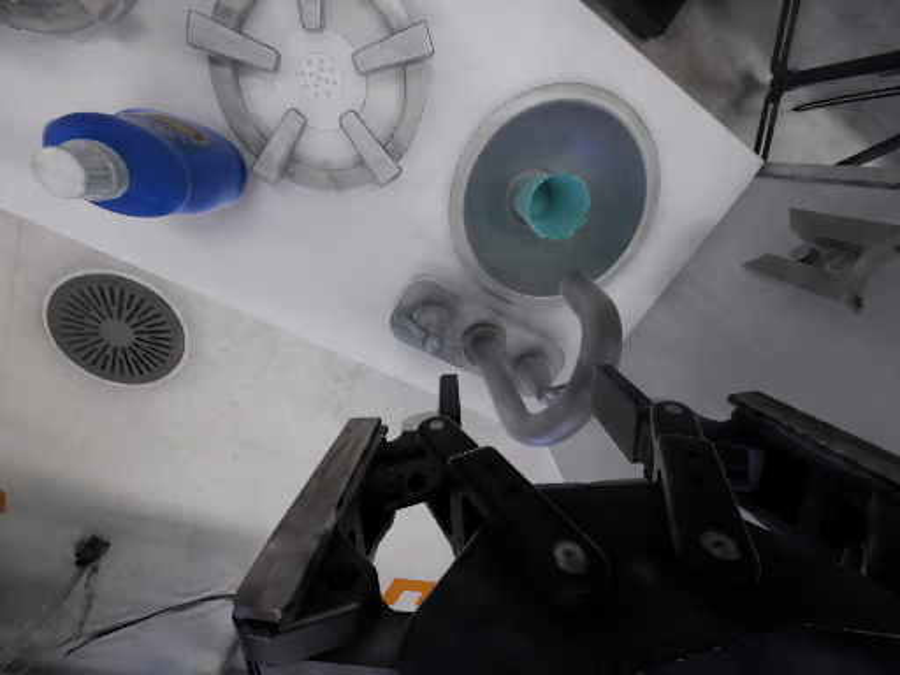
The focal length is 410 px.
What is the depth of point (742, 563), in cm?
6.6
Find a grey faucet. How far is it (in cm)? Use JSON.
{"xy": [600, 348], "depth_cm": 19.4}
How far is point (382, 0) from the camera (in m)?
0.241
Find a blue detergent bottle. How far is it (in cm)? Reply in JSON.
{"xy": [208, 167], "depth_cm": 22.2}
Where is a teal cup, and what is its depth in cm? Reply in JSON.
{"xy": [542, 201], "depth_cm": 37.0}
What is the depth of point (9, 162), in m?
0.265
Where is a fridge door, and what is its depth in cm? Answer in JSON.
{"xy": [881, 174], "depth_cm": 24.3}
